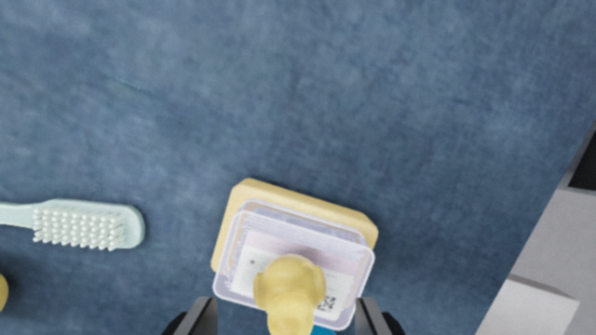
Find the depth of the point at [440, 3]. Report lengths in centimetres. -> 15.1 cm
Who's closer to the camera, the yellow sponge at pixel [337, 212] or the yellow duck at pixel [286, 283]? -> the yellow duck
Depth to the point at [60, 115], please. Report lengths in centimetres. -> 15.9 cm
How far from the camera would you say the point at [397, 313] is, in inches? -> 7.2 in
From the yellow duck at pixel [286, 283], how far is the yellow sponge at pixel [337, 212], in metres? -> 0.064 m
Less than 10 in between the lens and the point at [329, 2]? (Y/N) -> Y
